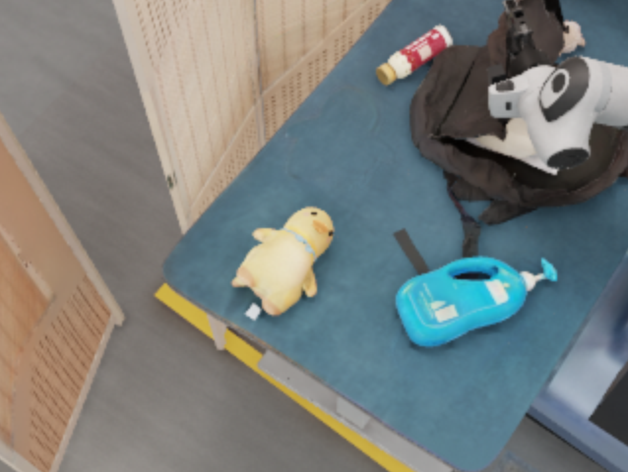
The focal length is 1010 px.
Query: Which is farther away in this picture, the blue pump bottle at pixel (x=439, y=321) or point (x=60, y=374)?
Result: point (x=60, y=374)
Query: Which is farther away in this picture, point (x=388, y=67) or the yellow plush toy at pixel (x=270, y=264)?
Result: point (x=388, y=67)
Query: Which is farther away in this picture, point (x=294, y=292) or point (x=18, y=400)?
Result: point (x=18, y=400)
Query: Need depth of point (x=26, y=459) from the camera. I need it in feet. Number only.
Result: 7.3
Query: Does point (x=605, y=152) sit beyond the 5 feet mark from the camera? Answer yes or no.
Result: Yes
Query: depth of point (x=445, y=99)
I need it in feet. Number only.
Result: 6.8
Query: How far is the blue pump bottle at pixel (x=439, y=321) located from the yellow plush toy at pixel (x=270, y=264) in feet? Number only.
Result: 1.0
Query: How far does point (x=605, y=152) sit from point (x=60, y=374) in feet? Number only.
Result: 4.3
